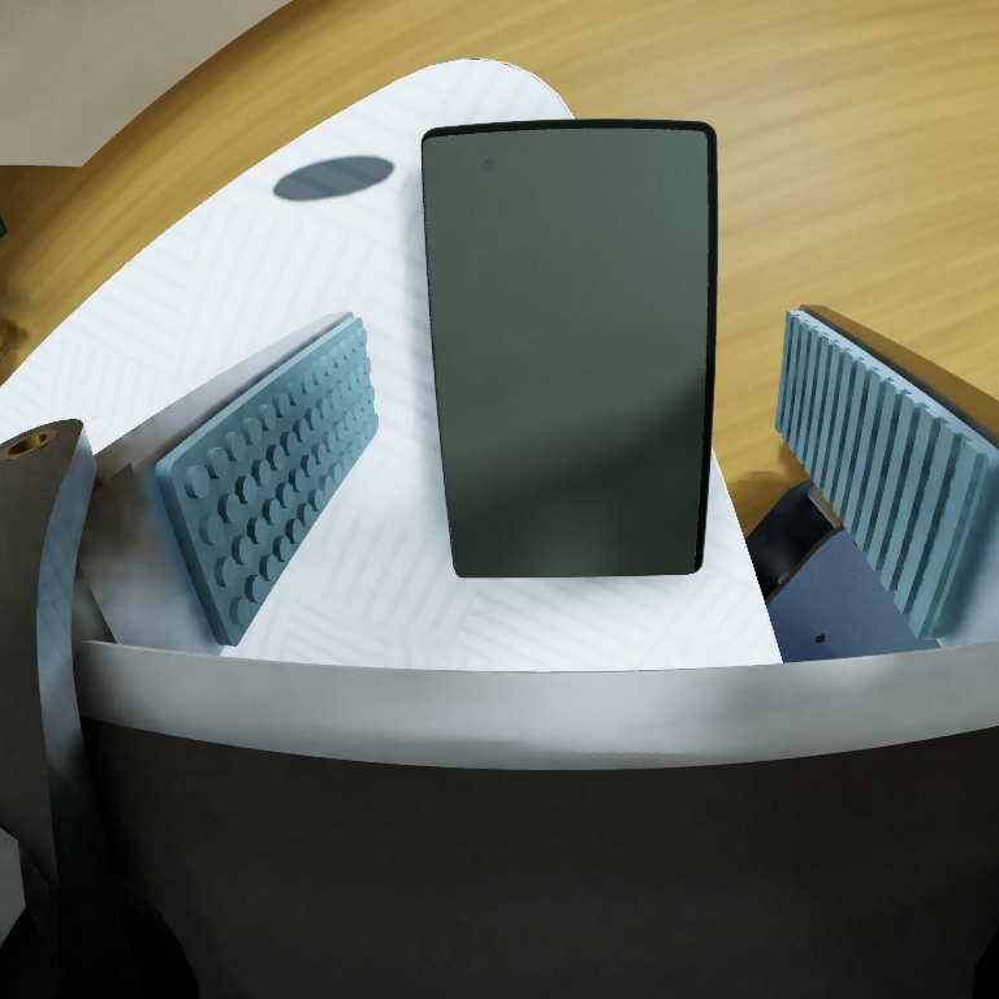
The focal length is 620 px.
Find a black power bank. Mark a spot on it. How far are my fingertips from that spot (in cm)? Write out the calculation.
Where the fingertips would meet: pixel (577, 356), depth: about 11.1 cm
Black power bank: pixel (602, 357), depth: about 10.5 cm
Ahead = object depth - fingertip depth = 10.5 - 11.1 = -0.6 cm
Right of the fingertips: about 0.4 cm
Down from the fingertips: about 0.2 cm
Total distance = sqrt(ahead^2 + right^2 + down^2) = sqrt((-0.6)^2 + 0.4^2 + 0.2^2) = 0.7 cm
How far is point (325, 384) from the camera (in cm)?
8.6
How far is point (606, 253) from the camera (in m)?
0.10
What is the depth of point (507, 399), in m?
0.11
